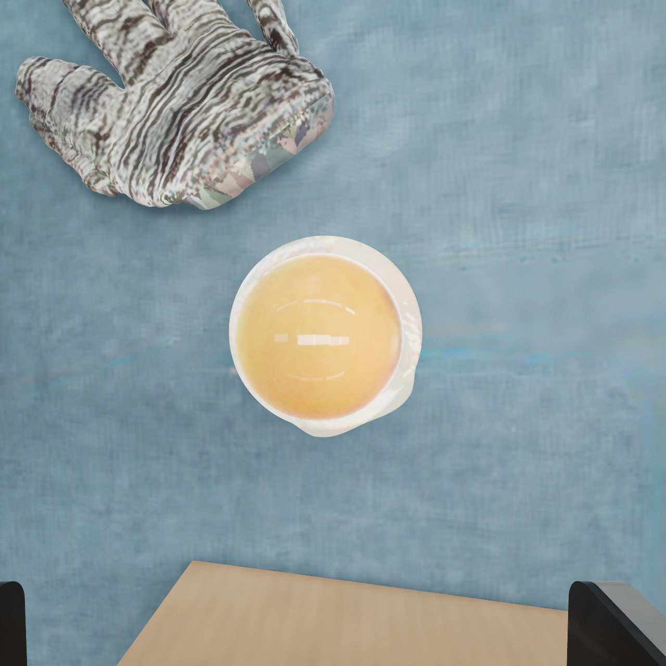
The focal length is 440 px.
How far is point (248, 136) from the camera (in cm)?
17.2
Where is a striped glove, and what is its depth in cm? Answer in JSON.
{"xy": [180, 120], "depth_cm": 18.1}
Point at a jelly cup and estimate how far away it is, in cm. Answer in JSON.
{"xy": [338, 355], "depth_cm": 15.2}
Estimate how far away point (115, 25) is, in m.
0.194
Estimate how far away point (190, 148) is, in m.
0.176
